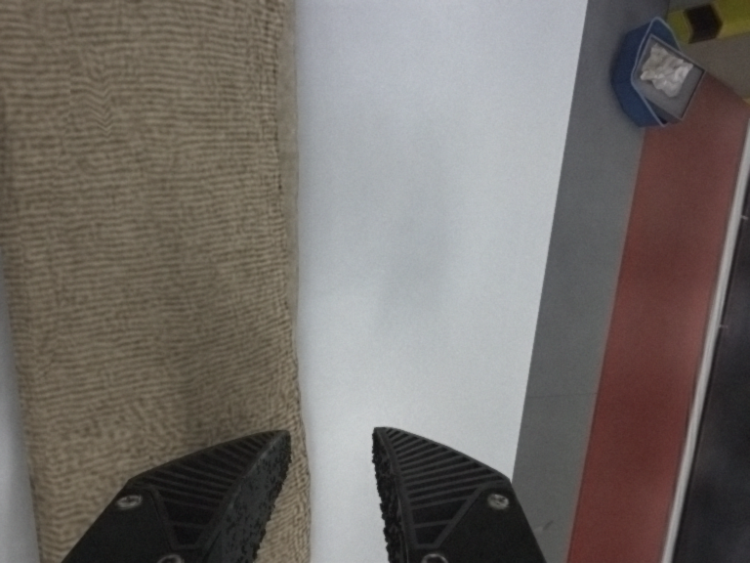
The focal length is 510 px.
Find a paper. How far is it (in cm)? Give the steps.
Position in the image: (668, 73)
Edges: (646, 60), (683, 82)
Span in pixels = sqrt((683 - 646)^2 + (82 - 60)^2) = 43 px
True span ≈ 14.2 cm
Distance = focal length * true span / span in pixels = 510 * 14.2 / 43 = 168.4 cm
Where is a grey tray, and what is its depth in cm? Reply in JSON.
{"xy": [668, 110], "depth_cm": 162.1}
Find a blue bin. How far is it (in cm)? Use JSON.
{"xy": [636, 101], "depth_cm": 160.4}
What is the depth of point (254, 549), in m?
0.129
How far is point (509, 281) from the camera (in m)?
0.257
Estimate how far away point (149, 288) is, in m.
0.144
